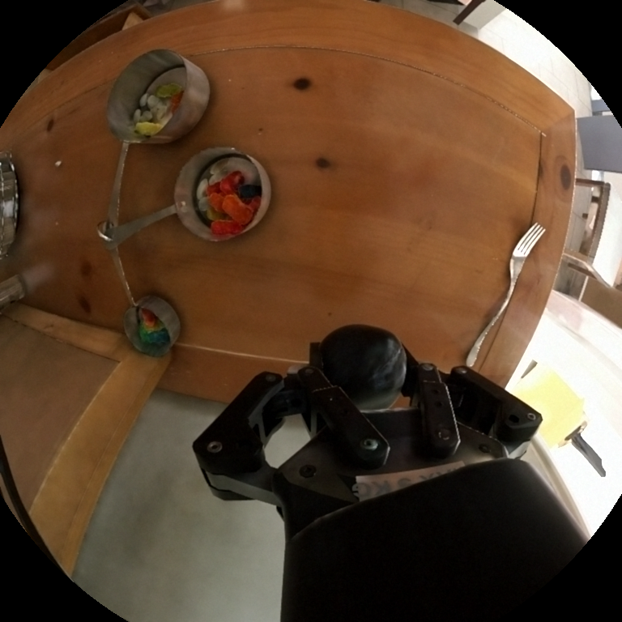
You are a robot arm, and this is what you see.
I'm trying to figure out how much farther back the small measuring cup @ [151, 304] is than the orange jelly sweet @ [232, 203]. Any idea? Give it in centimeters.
4 centimetres.
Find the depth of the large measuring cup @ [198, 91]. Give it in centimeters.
Depth: 12 centimetres.
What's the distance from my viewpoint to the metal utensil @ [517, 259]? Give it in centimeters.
I'd estimate 20 centimetres.
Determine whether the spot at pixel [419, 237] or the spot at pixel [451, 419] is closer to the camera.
The spot at pixel [451, 419] is in front.
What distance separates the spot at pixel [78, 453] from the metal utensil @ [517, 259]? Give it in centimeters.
45 centimetres or so.
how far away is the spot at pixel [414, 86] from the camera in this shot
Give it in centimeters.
Its depth is about 14 centimetres.
